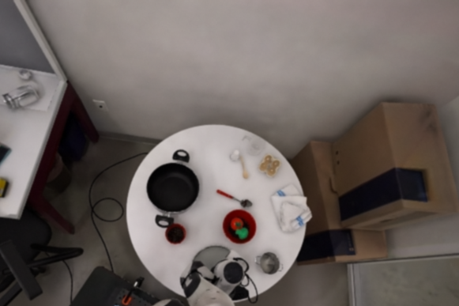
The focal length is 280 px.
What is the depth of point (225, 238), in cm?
137.7
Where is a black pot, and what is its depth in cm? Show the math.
Pixel: (171, 179)
Endpoints: (154, 169), (190, 208)
Size in the image = √((190 - 154)² + (208 - 169)²) = 53 px
True size ≈ 25.4 cm
Distance = focal length · true size / size in the image = 280 · 25.4 / 53 = 134.2 cm
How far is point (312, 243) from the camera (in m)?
1.889
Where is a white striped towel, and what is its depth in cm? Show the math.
Pixel: (287, 209)
Endpoints: (284, 187), (298, 227)
Size in the image = √((298 - 284)² + (227 - 187)²) = 42 px
True size ≈ 21.6 cm
Distance = focal length · true size / size in the image = 280 · 21.6 / 42 = 144.0 cm
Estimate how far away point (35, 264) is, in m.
1.282
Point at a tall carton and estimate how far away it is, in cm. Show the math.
Pixel: (398, 146)
Endpoints: (375, 107), (402, 225)
Size in the image = √((402 - 375)² + (225 - 107)²) = 121 px
True size ≈ 62.3 cm
Distance = focal length · true size / size in the image = 280 · 62.3 / 121 = 144.2 cm
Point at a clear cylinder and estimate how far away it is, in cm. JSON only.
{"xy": [24, 95], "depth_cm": 141.3}
